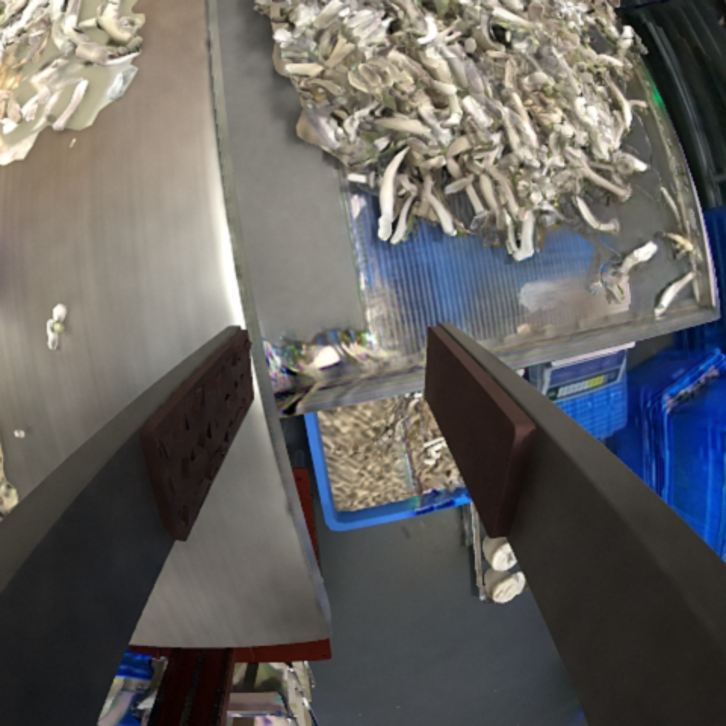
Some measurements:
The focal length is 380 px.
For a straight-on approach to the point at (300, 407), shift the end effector 4.2 centimetres left and 12.9 centimetres down.
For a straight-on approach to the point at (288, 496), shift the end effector 3.5 centimetres left and 12.4 centimetres down.
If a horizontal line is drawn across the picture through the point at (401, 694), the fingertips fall above it.
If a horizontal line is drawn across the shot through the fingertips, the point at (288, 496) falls below it.
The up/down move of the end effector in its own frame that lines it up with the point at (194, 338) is 2.4 centimetres down.
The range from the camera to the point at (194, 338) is 21.4 centimetres.
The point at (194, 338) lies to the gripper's left.
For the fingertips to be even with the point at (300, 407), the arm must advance 24.4 centimetres.
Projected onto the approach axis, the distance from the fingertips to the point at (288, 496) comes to 10.1 centimetres.
